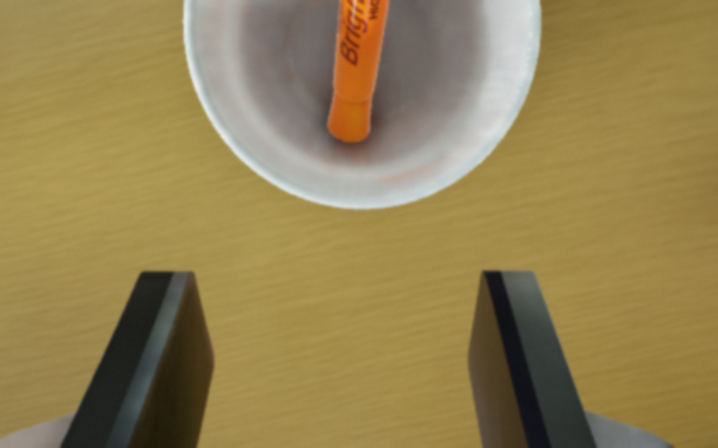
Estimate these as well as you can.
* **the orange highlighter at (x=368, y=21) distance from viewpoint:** 21.5 cm.
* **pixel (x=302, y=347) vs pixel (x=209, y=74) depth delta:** 11.3 cm.
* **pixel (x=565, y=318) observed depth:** 31.6 cm.
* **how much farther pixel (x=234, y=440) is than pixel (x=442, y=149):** 9.4 cm.
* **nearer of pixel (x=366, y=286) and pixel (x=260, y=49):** Pixel (x=260, y=49).
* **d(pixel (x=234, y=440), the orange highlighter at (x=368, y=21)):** 23.3 cm.
